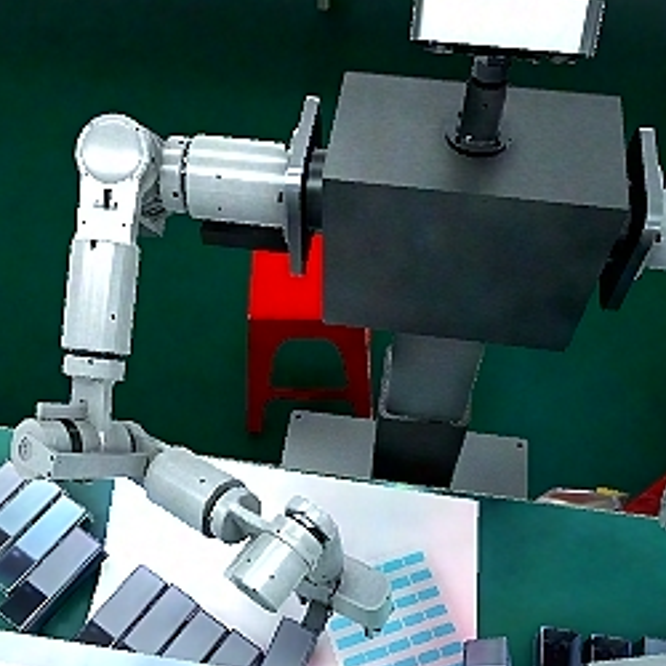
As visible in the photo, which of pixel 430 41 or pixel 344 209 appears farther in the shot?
pixel 344 209

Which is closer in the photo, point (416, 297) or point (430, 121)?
point (430, 121)

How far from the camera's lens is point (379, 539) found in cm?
115.0

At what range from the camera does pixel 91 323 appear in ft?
2.702

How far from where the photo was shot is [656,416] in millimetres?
2180

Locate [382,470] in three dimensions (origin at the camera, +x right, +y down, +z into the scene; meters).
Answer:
(0.084, 0.234, 1.279)

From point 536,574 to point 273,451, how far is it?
42.79 inches

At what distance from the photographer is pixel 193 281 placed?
248.1cm

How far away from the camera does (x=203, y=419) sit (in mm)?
2159

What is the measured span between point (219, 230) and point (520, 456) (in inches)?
42.92

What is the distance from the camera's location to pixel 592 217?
2.535 feet

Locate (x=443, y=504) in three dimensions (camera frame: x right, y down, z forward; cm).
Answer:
(17.5, 27.3, 118.7)

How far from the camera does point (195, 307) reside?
2.413 metres

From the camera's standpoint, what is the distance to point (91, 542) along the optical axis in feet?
3.597

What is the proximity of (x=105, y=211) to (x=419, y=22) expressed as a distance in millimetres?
392

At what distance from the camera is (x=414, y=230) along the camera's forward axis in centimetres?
82.0

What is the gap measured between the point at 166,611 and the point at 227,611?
0.305 ft

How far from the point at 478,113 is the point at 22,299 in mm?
1996

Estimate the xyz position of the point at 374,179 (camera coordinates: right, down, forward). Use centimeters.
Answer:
(4.1, -15.0, 78.3)

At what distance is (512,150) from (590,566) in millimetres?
659

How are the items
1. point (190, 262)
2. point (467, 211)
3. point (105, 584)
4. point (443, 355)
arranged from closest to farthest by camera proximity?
point (467, 211), point (443, 355), point (105, 584), point (190, 262)

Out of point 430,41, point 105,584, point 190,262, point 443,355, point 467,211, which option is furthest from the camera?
point 190,262

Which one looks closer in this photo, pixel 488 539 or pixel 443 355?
pixel 443 355
